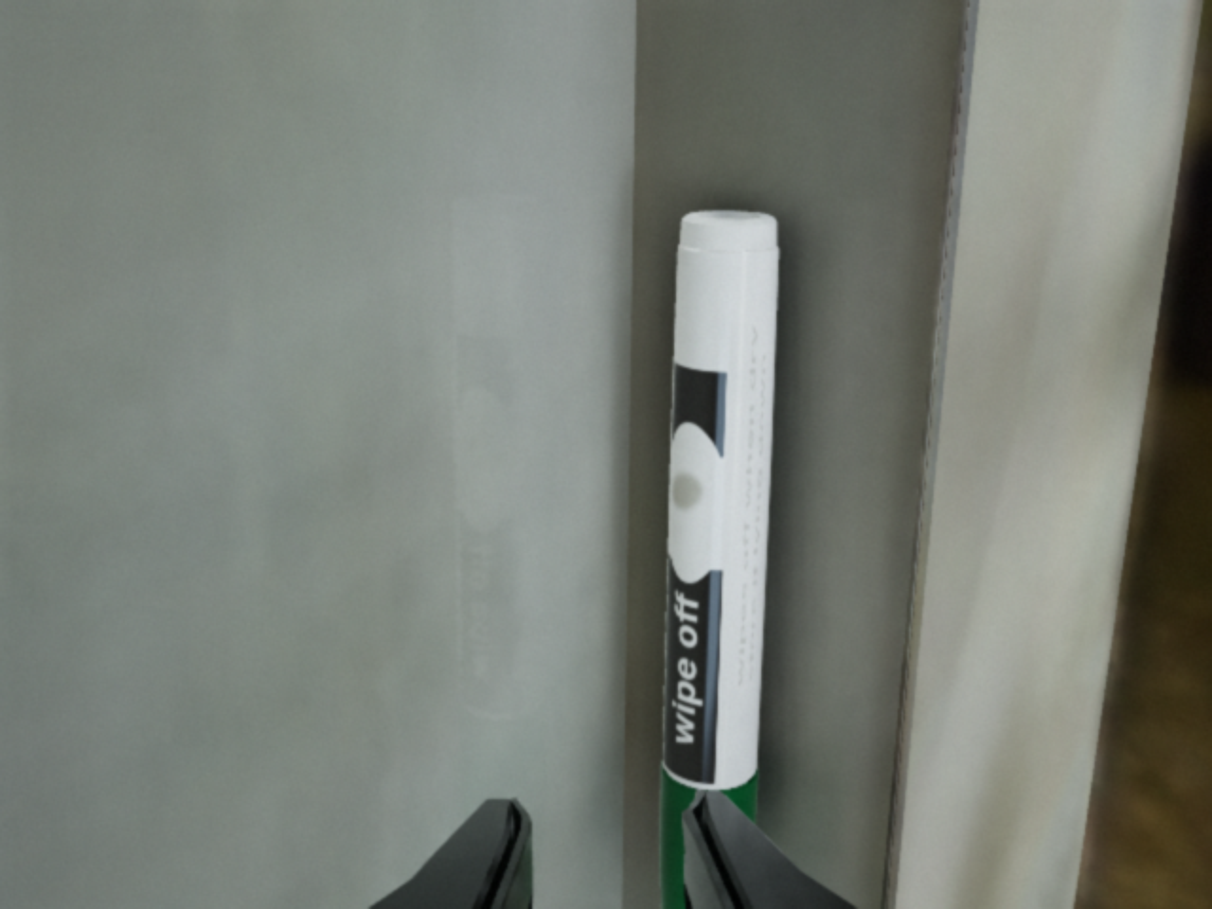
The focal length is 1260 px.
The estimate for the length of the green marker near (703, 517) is 101 mm.
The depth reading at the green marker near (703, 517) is 209 mm.
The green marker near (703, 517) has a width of 17 mm.
